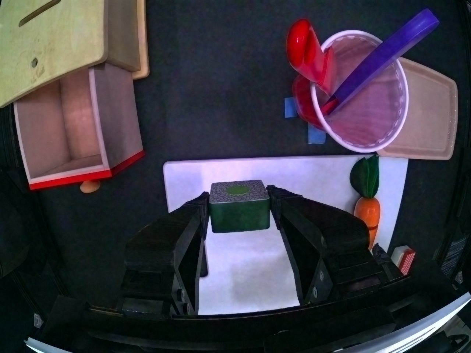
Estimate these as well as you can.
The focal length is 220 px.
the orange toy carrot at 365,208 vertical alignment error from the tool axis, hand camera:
Down: 8.2 cm
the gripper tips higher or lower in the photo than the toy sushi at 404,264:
Higher
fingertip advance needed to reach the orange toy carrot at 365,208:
6.4 cm
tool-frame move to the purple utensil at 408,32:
Right: 11.8 cm, then up: 12.1 cm, then forward: 0.6 cm
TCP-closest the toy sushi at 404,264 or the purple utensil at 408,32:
The purple utensil
